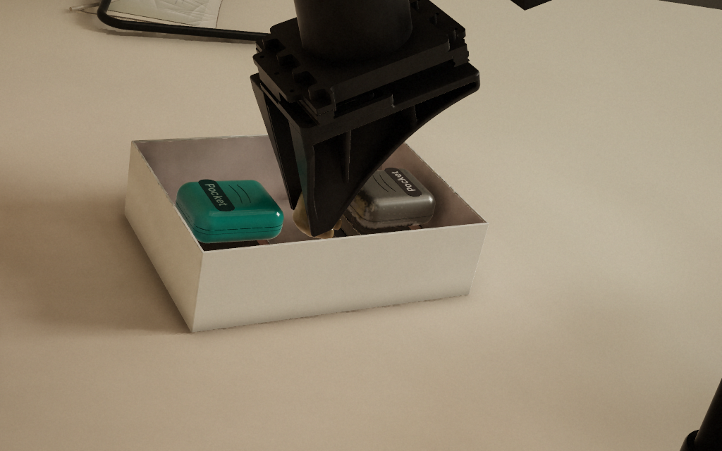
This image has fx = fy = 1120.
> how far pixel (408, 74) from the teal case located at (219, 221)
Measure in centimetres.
12.2 centimetres.
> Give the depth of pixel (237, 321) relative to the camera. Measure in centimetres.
56.1 centimetres.
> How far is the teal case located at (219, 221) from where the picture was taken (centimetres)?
57.2 centimetres.
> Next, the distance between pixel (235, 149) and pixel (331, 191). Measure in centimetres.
7.8 centimetres.
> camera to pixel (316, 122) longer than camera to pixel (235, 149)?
Nope.
